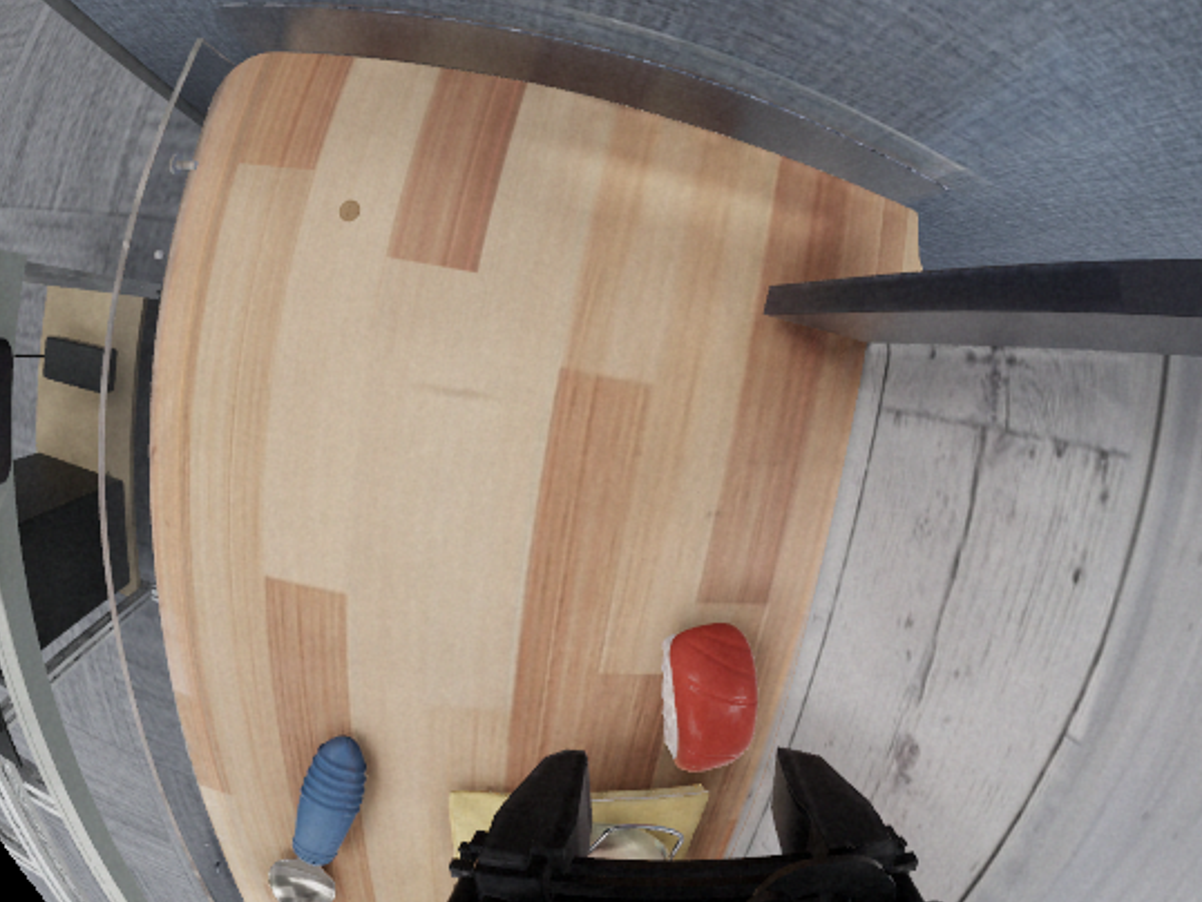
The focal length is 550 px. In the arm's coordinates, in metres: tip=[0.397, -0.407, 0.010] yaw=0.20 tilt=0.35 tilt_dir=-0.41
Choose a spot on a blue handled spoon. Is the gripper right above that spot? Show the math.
Blue handled spoon: at (322, 787)
Where the gripper would land: (632, 678)
Offset right in the picture ≈ -0.121 m
Offset up in the picture ≈ -0.034 m
Picture right, in the arm's axes = (cos(yaw), sin(yaw)) = (cos(0.20), sin(0.20)) = (0.980, 0.199)
Picture up, in the arm's axes = (-sin(yaw), cos(yaw)) = (-0.199, 0.980)
Move = offset right × picture right + offset up × picture up = -0.121 × (0.980, 0.199) + (-0.034) × (-0.199, 0.980) = (-0.112, -0.057) m
New position = tip + move = (0.397, -0.407) + (-0.112, -0.057) = (0.285, -0.464) m
Distance to move = √((-0.112)² + (-0.057)²) = 0.126 m
Lined up (within 0.02 m)? 0.126 ≥ 0.02, so no
